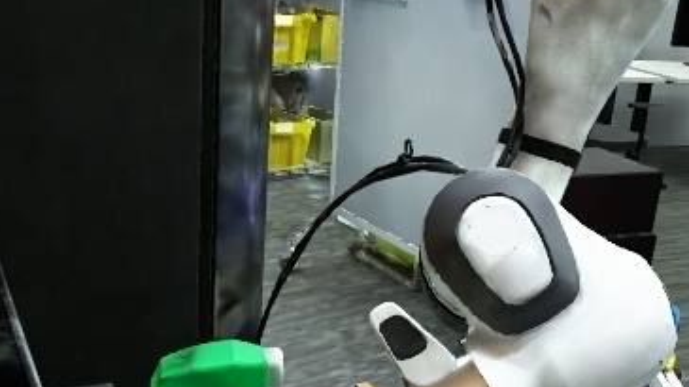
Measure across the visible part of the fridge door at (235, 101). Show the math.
True span ≈ 6.6 cm
Edges: (215, 101), (271, 103)
Span in the image = √((271 − 215)² + (103 − 101)²) = 56 px
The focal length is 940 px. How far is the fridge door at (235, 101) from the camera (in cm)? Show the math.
Depth = focal length × true span / span in the image = 940 × 6.6 / 56 = 110.8 cm
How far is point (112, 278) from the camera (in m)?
1.083
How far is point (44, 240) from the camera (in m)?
1.032
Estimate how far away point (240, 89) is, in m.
1.077
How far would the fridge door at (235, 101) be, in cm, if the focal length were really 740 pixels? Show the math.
Depth = focal length × true span / span in the image = 740 × 6.6 / 56 = 87.2 cm
